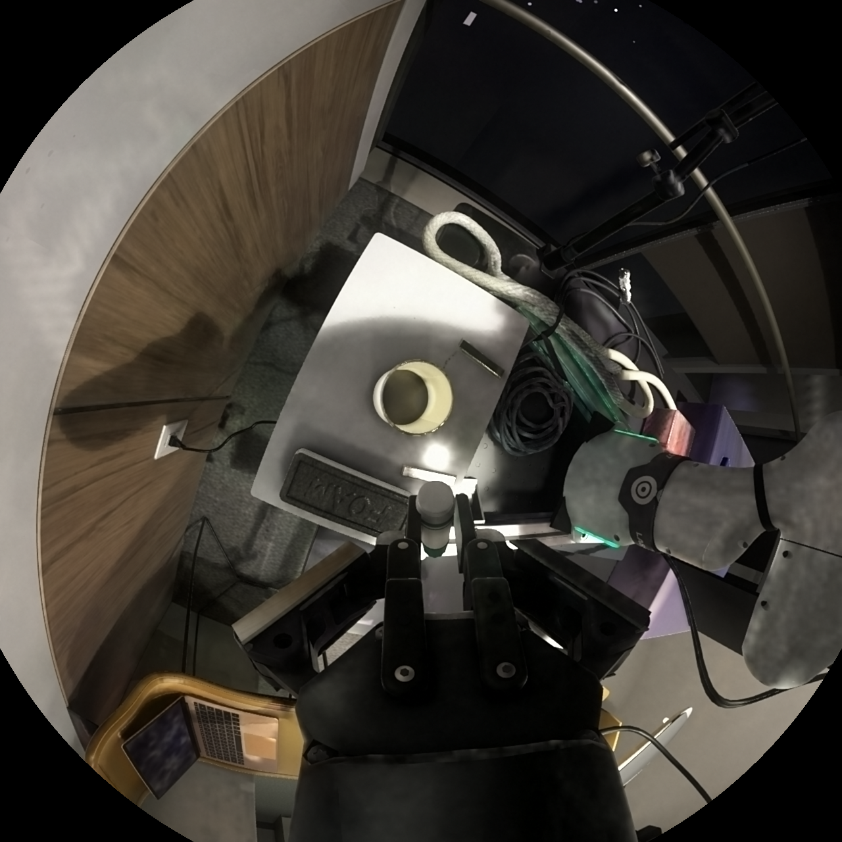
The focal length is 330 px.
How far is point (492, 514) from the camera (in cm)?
41.7
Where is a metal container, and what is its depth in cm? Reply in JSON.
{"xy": [420, 411], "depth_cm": 32.8}
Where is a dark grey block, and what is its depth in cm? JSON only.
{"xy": [355, 489], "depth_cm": 29.4}
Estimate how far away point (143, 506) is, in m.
0.560
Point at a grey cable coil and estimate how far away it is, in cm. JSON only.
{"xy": [546, 368], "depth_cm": 41.5}
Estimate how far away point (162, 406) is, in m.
0.526
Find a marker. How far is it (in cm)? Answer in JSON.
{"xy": [438, 503], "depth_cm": 14.0}
